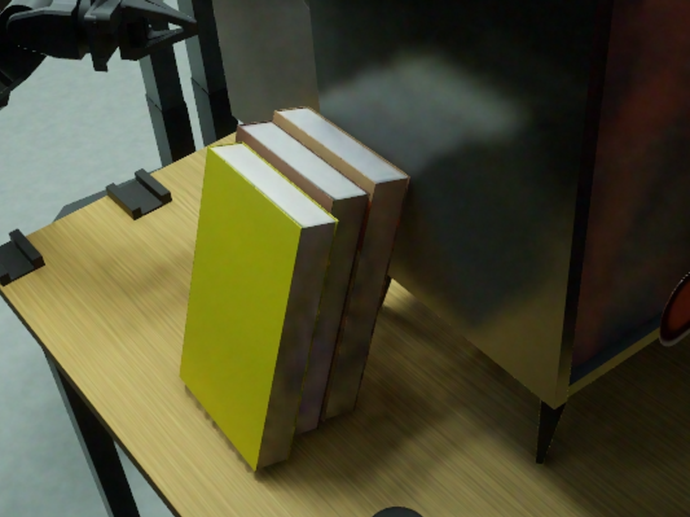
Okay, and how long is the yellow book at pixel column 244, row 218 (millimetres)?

Best guess, 278 mm.

